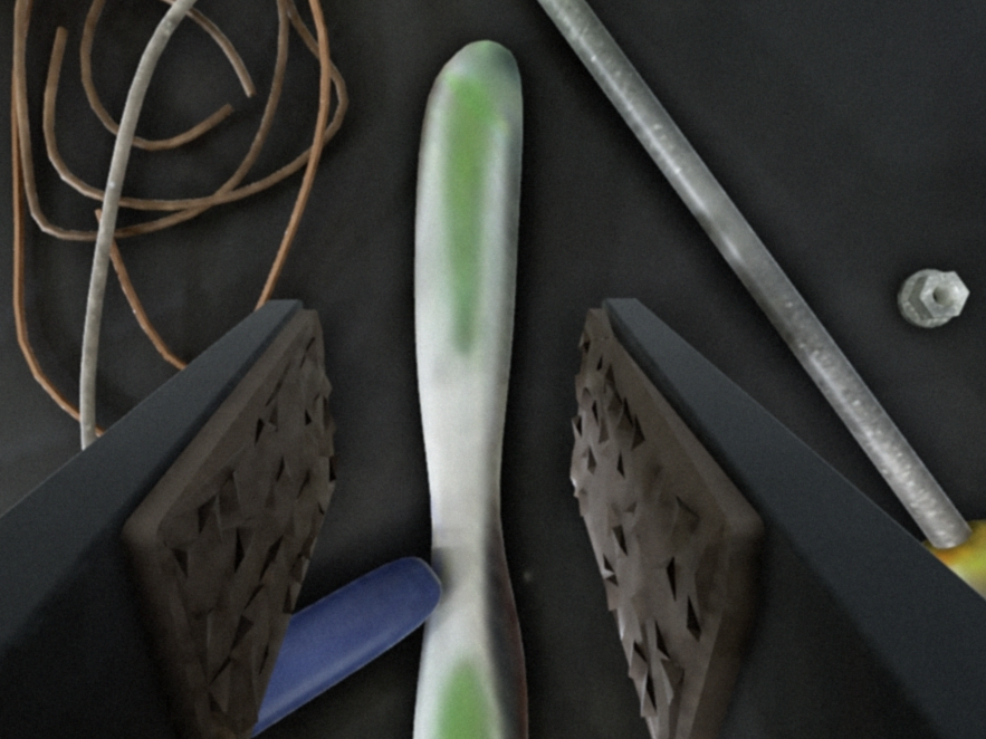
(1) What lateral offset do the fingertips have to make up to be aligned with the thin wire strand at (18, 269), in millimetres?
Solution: Laterally, the thin wire strand at (18, 269) lies away from the gripper tips by 70 millimetres left.
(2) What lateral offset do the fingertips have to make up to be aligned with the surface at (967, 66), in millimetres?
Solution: Laterally, the surface at (967, 66) lies away from the gripper tips by 85 millimetres right.
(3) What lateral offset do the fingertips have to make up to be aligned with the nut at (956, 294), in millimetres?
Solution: Laterally, the nut at (956, 294) lies away from the gripper tips by 79 millimetres right.
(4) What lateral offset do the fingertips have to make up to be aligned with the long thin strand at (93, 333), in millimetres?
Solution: Laterally, the long thin strand at (93, 333) lies away from the gripper tips by 55 millimetres left.
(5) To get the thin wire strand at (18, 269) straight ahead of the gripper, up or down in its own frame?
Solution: For pointing at the thin wire strand at (18, 269), the required vertical shift in gripper coordinates is up.
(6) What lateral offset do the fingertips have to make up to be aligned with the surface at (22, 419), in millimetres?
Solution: Laterally, the surface at (22, 419) lies away from the gripper tips by 71 millimetres left.
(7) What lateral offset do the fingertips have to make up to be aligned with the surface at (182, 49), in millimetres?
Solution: Laterally, the surface at (182, 49) lies away from the gripper tips by 44 millimetres left.
